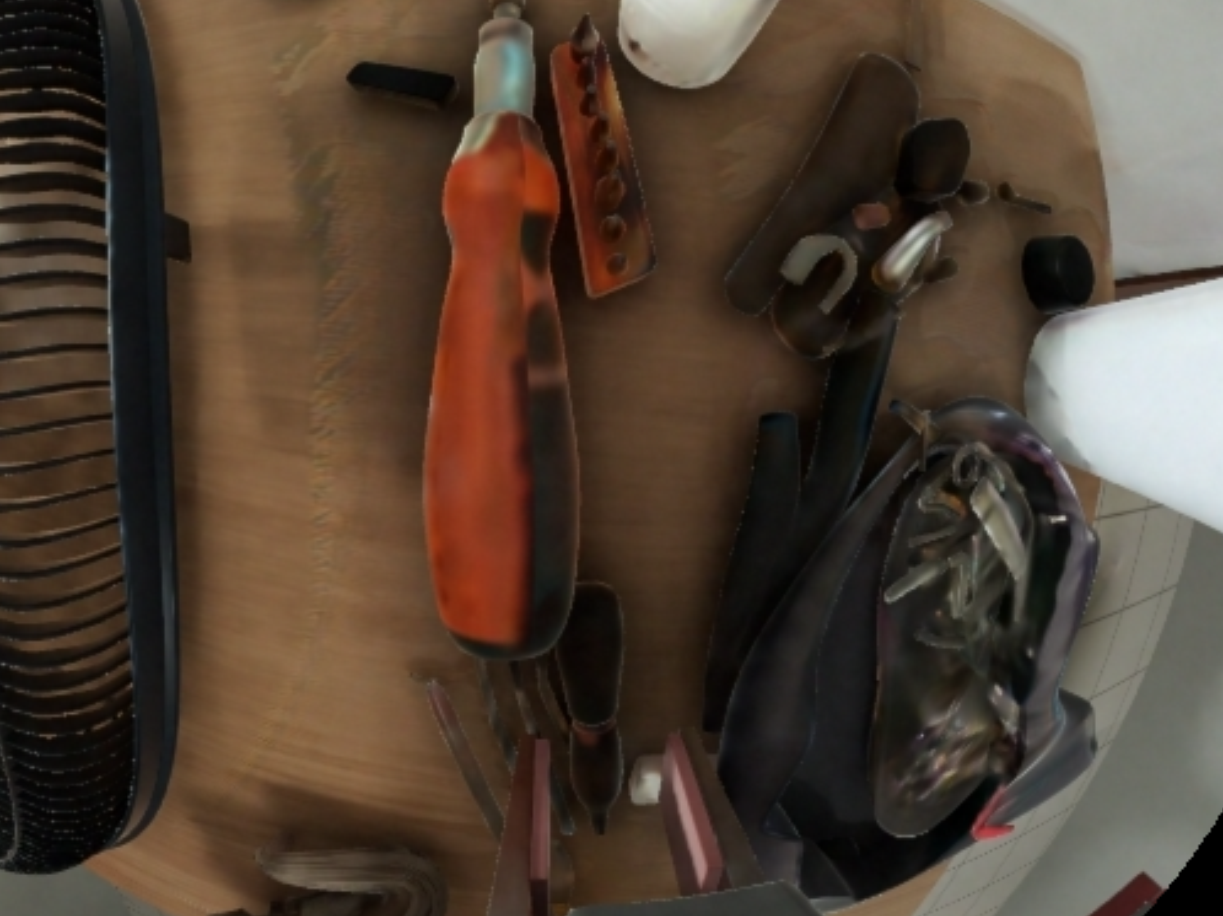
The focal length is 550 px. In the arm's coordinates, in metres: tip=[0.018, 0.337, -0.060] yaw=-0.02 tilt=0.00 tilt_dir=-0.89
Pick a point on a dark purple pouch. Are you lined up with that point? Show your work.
Dark purple pouch: at (816, 642)
Where the gripper would land: (598, 708)
Offset right in the image ≈ 0.058 m
Offset up in the image ≈ 0.021 m
Image right, in the arm's axes = (cos(yaw), sin(yaw)) = (cos(-0.02), sin(-0.02)) = (1.000, -0.020)
Image up, in the arm's axes = (-sin(yaw), cos(yaw)) = (0.020, 1.000)
Move = offset right · image right + offset up · image up = 0.058 · (1.000, -0.020) + 0.021 · (0.020, 1.000) = (0.058, 0.020) m
Goal = tip + move = (0.018, 0.337) + (0.058, 0.020) = (0.076, 0.357) m
Length of the move = √(0.058² + 0.020²) = 0.061 m
Lined up (within 0.02 m)? 0.061 ≥ 0.02, so no
